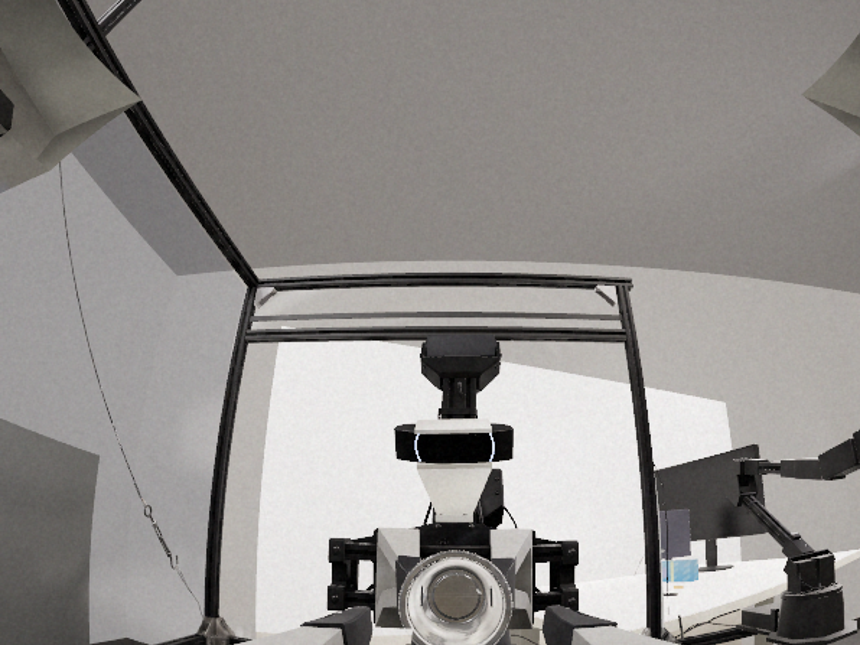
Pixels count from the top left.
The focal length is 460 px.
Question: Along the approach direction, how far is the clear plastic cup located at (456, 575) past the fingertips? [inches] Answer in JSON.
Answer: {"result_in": 2.3}

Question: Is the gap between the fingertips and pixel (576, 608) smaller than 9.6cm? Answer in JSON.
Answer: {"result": false}

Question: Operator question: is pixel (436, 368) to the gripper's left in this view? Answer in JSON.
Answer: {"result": true}

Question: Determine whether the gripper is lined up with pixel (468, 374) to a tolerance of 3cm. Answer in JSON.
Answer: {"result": false}

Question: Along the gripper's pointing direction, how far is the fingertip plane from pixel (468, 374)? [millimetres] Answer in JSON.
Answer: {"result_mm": 420}

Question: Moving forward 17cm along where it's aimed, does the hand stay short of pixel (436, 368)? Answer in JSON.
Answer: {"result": true}

